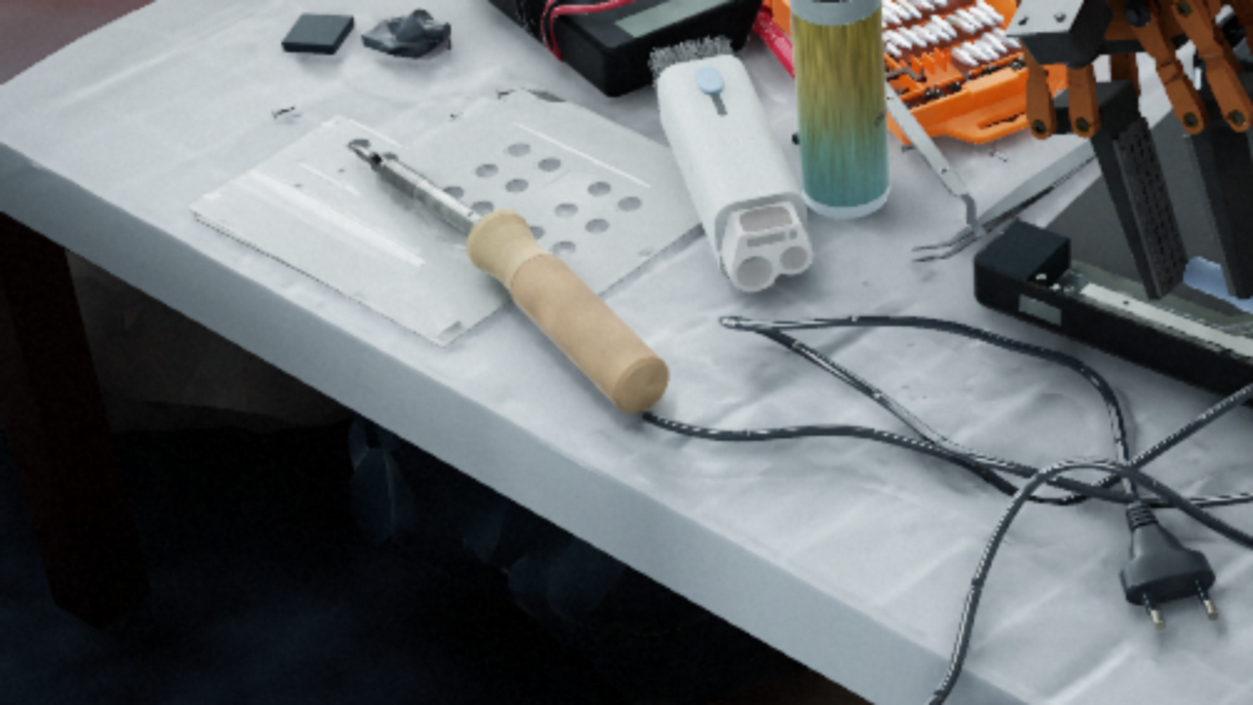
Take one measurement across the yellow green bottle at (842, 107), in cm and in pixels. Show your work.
Actual span ≈ 3.5 cm
Edges: (797, 110), (886, 106)
Apparent span = √((886 - 797)² + (110 - 106)²) = 89 px
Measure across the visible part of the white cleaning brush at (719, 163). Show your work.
Actual span ≈ 3.9 cm
Edges: (685, 177), (776, 141)
Apparent span = √((776 - 685)² + (177 - 141)²) = 98 px
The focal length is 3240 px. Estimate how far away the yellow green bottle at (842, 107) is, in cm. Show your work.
Depth = focal length × actual span / apparent span = 3240 × 3.5 / 89 = 127.4 cm
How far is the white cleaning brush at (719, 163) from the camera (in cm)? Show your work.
Depth = focal length × actual span / apparent span = 3240 × 3.9 / 98 = 128.9 cm
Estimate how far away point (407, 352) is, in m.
1.250
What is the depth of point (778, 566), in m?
1.143
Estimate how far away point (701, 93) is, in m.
1.308
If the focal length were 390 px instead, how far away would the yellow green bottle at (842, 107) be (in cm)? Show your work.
Depth = focal length × actual span / apparent span = 390 × 3.5 / 89 = 15.3 cm
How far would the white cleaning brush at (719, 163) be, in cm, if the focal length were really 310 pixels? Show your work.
Depth = focal length × actual span / apparent span = 310 × 3.9 / 98 = 12.3 cm
